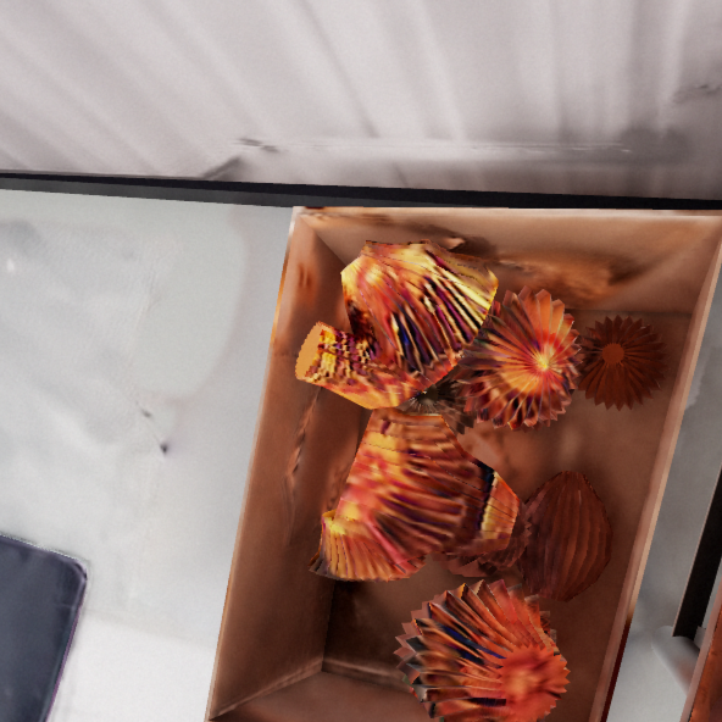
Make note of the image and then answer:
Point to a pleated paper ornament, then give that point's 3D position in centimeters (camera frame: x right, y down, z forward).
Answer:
(392, 307), at (2.5, -4.2, 65.4)

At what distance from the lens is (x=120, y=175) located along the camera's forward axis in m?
1.110

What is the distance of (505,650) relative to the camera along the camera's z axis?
60.6 cm

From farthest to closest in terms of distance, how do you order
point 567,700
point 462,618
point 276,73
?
point 567,700, point 276,73, point 462,618

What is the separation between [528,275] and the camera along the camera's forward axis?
2.770 ft

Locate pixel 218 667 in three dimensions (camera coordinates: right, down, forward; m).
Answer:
(-0.119, 0.257, 0.684)

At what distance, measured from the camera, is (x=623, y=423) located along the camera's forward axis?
2.959 feet

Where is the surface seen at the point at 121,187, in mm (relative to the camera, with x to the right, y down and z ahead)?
(-322, -233, 1125)

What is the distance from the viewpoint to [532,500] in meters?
0.837

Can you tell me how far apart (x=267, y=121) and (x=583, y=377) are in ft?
1.403

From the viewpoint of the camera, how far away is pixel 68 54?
81.2 centimetres

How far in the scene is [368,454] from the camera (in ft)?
2.322

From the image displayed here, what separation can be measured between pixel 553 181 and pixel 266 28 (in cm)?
36.3

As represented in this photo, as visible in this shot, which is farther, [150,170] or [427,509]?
[150,170]

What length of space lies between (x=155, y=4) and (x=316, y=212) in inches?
8.48

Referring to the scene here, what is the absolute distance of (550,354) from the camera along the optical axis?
67.3 cm

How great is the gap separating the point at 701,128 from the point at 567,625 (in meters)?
0.519

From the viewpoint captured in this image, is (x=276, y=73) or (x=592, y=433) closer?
(x=276, y=73)
